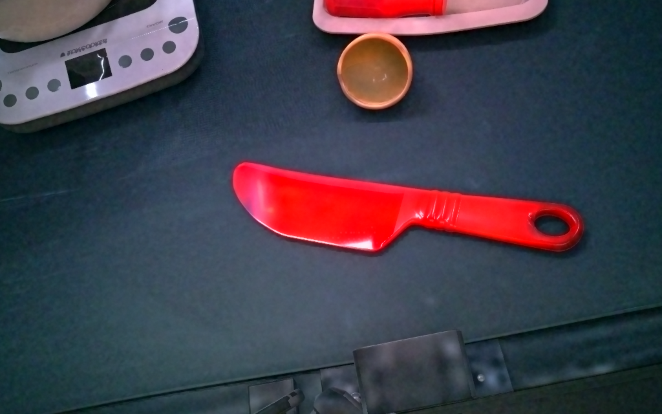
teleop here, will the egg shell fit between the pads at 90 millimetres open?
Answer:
yes
